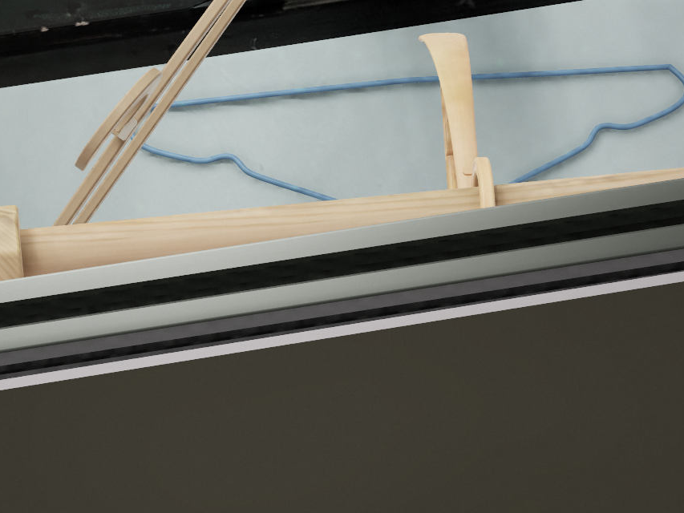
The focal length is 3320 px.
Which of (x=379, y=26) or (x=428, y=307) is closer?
(x=428, y=307)

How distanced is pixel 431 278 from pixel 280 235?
1.646ft

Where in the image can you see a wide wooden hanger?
(458,60)

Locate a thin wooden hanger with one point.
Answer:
(117,123)

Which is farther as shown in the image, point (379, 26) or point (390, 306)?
point (379, 26)

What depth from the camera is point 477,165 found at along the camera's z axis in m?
1.723

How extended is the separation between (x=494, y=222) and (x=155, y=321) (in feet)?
0.427

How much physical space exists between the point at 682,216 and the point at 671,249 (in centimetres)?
2.1

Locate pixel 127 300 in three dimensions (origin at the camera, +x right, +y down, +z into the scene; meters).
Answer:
(-0.078, 0.016, 1.212)

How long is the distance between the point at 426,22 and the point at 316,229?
2.506ft

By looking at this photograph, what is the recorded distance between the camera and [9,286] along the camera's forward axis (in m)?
1.203

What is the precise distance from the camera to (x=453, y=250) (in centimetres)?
122.4

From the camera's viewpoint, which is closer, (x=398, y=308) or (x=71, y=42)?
(x=398, y=308)

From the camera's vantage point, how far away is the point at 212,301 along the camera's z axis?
3.944ft

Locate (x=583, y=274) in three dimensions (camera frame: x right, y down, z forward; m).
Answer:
(0.089, 0.007, 1.219)

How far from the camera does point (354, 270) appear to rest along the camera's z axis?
1.219m

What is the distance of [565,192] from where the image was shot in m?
1.718

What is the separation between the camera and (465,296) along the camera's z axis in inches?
48.43

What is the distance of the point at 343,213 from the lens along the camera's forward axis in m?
1.710
